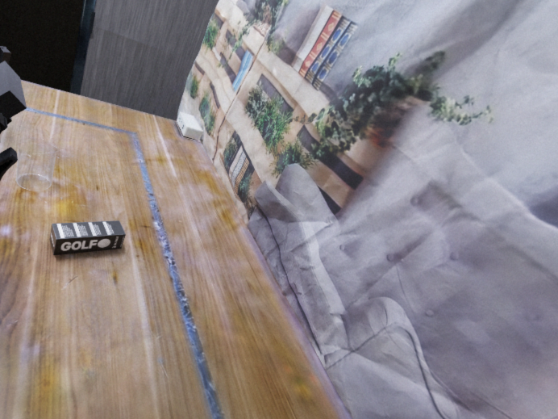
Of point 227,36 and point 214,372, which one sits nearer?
point 214,372

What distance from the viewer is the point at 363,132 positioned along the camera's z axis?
661 mm

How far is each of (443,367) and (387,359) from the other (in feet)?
0.296

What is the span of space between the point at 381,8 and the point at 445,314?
552 millimetres

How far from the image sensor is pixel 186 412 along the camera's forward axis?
471 mm

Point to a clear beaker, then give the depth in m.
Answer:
(38,158), 0.611 m

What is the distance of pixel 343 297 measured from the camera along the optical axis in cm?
65.7

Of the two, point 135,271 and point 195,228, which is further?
point 195,228

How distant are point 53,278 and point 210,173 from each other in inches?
25.85

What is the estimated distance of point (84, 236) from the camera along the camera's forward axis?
1.881ft

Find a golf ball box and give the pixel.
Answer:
(69, 234)

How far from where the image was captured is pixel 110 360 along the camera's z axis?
0.468 metres

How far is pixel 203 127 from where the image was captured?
1.300m

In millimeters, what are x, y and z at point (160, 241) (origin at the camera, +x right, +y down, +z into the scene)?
(-276, 74, 726)

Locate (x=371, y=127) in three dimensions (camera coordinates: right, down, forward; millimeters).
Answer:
(167, -153, 650)

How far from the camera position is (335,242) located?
696 mm

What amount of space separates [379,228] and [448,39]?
31.7 centimetres

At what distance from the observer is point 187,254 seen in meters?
0.737

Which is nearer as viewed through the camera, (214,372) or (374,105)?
(214,372)
